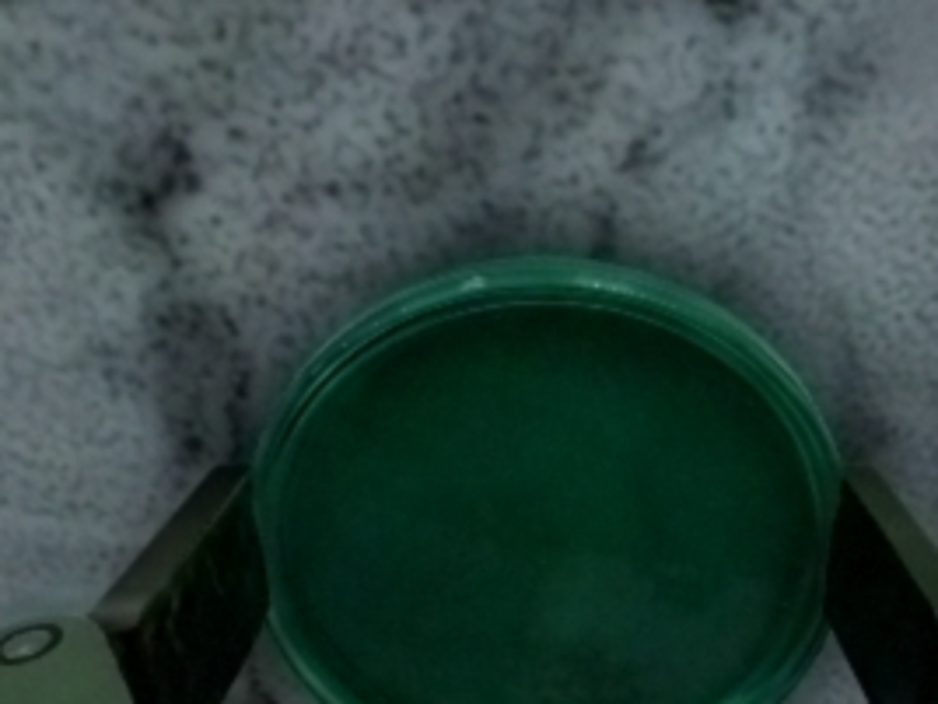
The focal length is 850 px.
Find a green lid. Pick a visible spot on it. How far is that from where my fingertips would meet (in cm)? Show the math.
Where the fingertips would meet: pixel (547, 488), depth ≈ 13.4 cm
Green lid: pixel (547, 530), depth ≈ 12.1 cm
Forward = object depth - fingertip depth = 12.1 - 13.4 = -1.3 cm
Right of the fingertips ≈ 0.0 cm
Down from the fingertips ≈ 0.5 cm
Distance = √(forward² + right² + down²) = √((-1.3)² + 0.0² + 0.5²) = 1.4 cm
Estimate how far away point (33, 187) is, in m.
0.11
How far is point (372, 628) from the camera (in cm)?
12.8
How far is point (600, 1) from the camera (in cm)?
10.1
